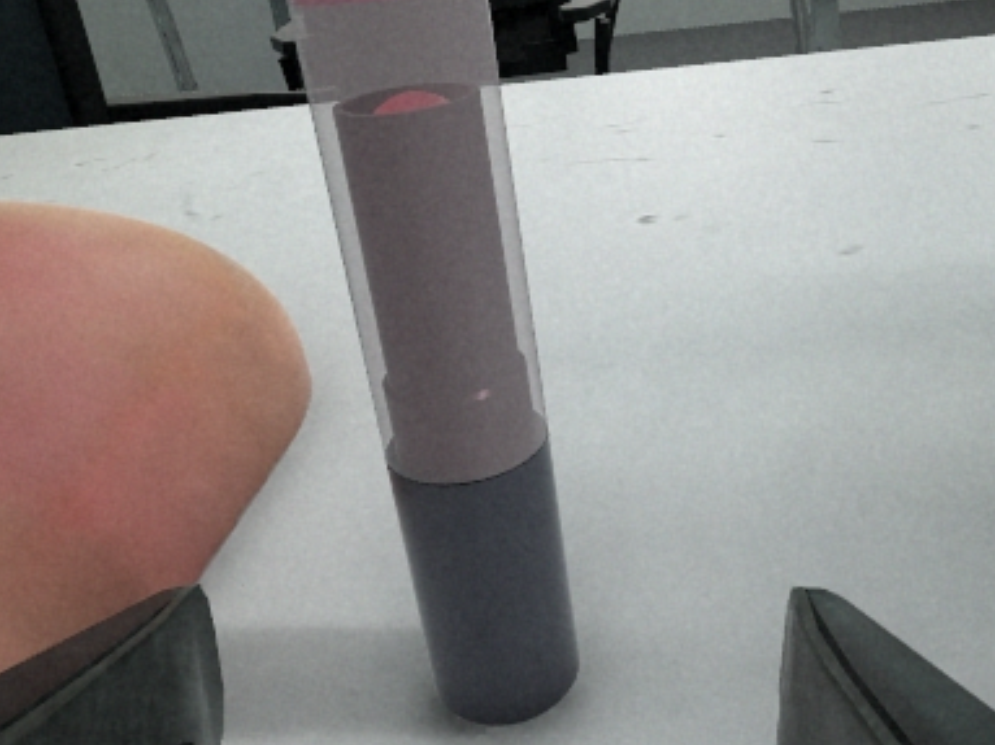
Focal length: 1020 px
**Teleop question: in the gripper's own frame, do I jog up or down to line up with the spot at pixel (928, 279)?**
down

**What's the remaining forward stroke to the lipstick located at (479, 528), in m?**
roughly 0.030 m

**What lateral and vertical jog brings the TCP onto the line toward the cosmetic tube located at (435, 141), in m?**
left by 0.006 m / up by 0.036 m

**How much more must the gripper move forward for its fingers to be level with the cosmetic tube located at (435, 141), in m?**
roughly 0.029 m

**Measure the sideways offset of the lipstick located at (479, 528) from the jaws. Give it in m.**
left by 0.004 m

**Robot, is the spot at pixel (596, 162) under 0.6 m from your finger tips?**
yes

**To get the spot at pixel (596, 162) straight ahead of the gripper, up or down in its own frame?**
down

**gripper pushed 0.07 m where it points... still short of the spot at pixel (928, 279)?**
yes

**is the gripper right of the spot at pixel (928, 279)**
no

